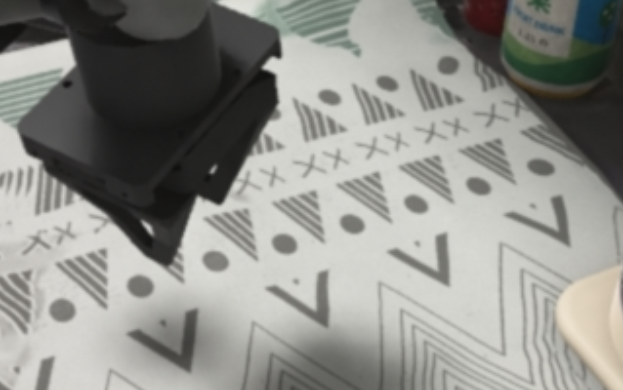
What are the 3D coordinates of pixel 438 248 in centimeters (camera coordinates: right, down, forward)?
(7.6, 3.2, 77.5)

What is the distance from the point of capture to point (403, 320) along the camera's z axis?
729 millimetres

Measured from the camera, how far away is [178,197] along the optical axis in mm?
543

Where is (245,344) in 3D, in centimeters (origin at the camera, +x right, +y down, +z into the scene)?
(-3.6, 8.1, 71.1)

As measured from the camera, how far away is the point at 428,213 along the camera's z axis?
0.798 m

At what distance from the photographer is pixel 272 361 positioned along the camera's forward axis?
70.3cm

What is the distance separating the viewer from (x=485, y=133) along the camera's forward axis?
2.821ft

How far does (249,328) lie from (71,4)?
31.7cm

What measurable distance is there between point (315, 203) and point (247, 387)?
0.500 feet

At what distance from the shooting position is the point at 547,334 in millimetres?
724

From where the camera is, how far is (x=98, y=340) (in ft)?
2.338

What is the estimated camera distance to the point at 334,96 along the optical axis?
88.4 centimetres

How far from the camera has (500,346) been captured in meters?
0.717

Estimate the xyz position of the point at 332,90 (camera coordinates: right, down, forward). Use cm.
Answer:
(1.5, -7.1, 88.9)

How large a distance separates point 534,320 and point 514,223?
0.267ft
